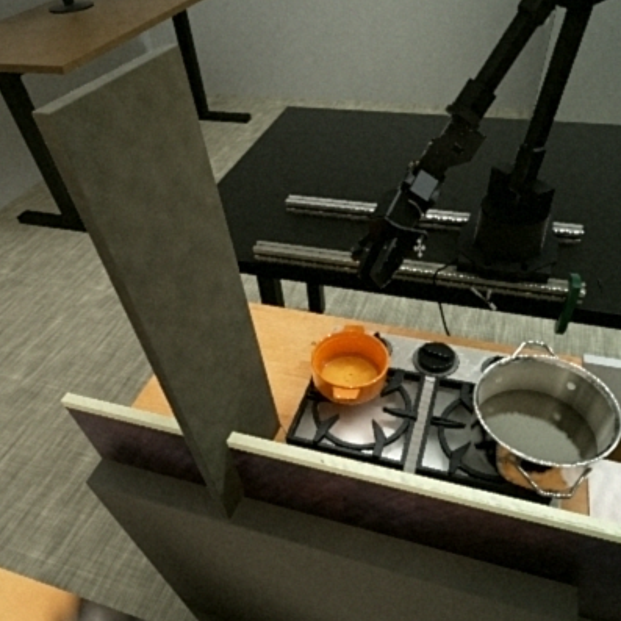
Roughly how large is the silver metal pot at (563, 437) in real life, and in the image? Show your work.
Real span ≈ 14.7 cm
Edges: (503, 477), (578, 366)
Span in the image = √((578 − 503)² + (477 − 366)²) = 134 px
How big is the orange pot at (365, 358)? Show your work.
Real span ≈ 9.1 cm
Edges: (311, 364), (387, 364)
Span in the image = 387 − 311 = 76 px
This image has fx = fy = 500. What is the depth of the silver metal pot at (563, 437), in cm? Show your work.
Distance = focal length × real span ÷ span in the image = 500 × 14.7 ÷ 134 = 54.9 cm
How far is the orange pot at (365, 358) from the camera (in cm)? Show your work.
Distance = focal length × real span ÷ span in the image = 500 × 9.1 ÷ 76 = 59.9 cm
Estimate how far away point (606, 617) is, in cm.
51.2
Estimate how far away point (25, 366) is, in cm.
176.1
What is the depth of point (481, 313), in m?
1.799
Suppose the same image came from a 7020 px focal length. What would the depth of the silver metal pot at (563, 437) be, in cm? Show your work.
Distance = focal length × real span ÷ span in the image = 7020 × 14.7 ÷ 134 = 770.1 cm
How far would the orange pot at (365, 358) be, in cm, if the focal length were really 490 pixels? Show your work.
Distance = focal length × real span ÷ span in the image = 490 × 9.1 ÷ 76 = 58.7 cm
